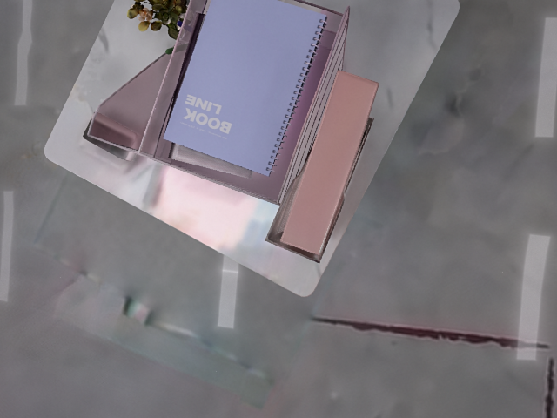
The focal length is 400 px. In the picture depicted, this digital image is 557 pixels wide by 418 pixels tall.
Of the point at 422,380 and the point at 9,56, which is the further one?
the point at 9,56

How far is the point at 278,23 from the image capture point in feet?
2.01

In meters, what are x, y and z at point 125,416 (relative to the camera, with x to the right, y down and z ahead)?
(-0.646, 0.878, 1.689)

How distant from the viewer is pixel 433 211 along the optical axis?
5.082 ft

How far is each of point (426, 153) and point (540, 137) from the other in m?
0.42

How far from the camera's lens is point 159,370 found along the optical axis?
167.3cm

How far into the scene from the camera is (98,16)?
1.71 metres

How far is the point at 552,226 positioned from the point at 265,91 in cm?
139.4

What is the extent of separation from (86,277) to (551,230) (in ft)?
6.14

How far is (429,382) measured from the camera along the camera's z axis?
1.55 m

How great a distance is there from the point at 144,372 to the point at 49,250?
0.67 m

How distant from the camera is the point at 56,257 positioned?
1729mm

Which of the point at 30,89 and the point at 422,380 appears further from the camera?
the point at 30,89

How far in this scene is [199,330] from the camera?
165.4cm

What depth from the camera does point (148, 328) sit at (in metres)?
1.68

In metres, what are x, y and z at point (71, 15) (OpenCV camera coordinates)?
(-0.893, -0.836, 1.726)

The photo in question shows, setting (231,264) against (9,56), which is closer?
(231,264)

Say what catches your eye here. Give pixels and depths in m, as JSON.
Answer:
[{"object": "light purple spiral notebook", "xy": [244, 129], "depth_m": 0.617}, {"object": "salmon pink box", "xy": [332, 158], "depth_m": 0.534}]
